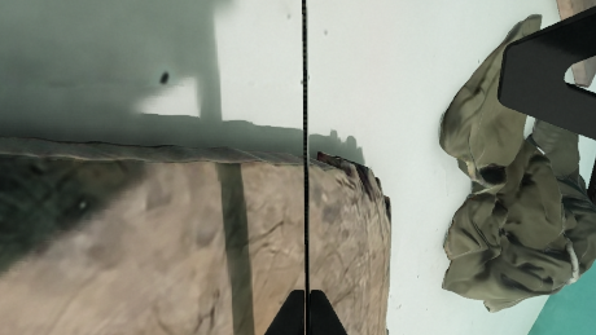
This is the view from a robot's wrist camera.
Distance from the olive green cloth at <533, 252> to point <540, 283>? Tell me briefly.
About 2.8 centimeters, straight-line.
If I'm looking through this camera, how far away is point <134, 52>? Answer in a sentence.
It's about 18.0 centimeters away.
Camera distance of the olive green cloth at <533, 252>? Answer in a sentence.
I'd say 42.4 centimeters.
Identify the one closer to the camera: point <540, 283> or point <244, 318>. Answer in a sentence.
Point <244, 318> is nearer the lens.
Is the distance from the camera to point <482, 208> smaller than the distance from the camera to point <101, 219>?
No.
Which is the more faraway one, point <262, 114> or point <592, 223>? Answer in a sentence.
That's point <592, 223>.
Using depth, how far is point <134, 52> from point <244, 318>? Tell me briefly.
Roughly 11.7 centimeters in a straight line.
